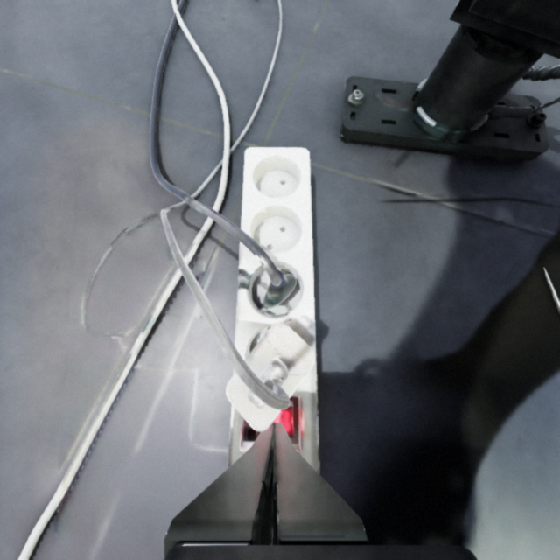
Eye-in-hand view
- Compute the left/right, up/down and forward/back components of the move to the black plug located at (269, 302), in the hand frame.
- 0.4 cm left, 7.3 cm up, 2.5 cm forward
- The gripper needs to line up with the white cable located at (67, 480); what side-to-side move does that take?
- 14.6 cm left
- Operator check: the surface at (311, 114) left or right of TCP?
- right
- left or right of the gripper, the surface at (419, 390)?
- right
